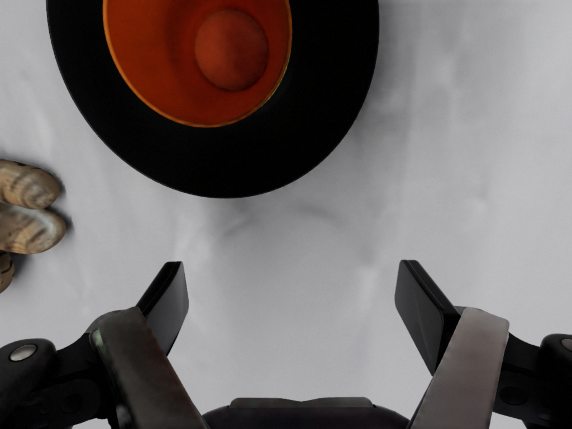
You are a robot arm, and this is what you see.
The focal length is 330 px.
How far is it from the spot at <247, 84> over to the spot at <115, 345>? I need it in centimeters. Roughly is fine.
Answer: 19cm
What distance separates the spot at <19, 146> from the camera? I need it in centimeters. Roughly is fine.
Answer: 26cm
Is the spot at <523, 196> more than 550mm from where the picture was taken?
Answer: no
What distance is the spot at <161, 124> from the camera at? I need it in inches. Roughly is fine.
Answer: 9in
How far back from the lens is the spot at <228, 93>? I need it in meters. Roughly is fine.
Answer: 0.22m
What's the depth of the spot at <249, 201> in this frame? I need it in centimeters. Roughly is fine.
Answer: 28cm
